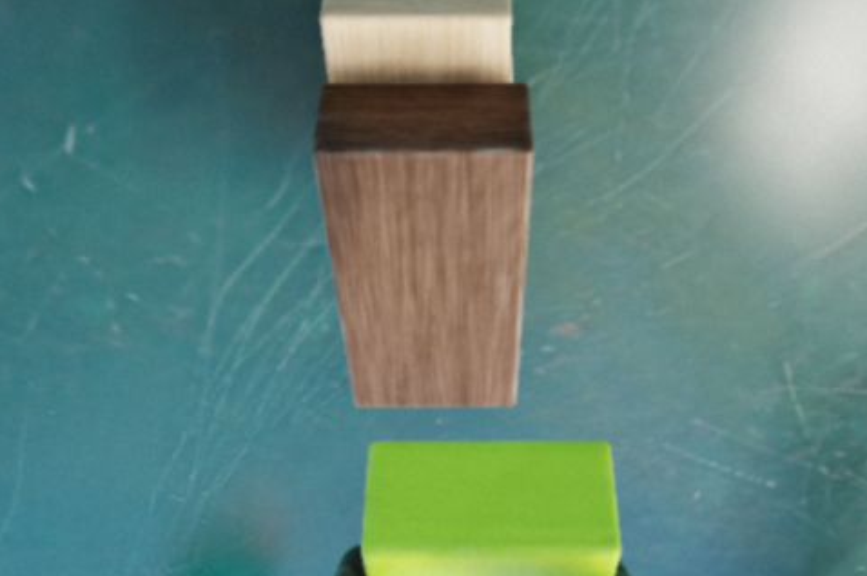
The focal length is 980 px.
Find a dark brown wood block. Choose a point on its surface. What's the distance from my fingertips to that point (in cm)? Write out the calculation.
Where the fingertips would meet: at (487, 574), depth: about 11.9 cm
Dark brown wood block: at (409, 183), depth: about 12.8 cm
Ahead = object depth - fingertip depth = 12.8 - 11.9 = 0.9 cm
Right of the fingertips: about -1.0 cm
Down from the fingertips: about -4.9 cm
Total distance = sqrt(ahead^2 + right^2 + down^2) = sqrt(0.9^2 + (-1.0)^2 + (-4.9)^2) = 5.1 cm
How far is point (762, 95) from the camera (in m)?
0.190
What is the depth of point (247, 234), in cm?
21.9
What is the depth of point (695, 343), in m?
0.254
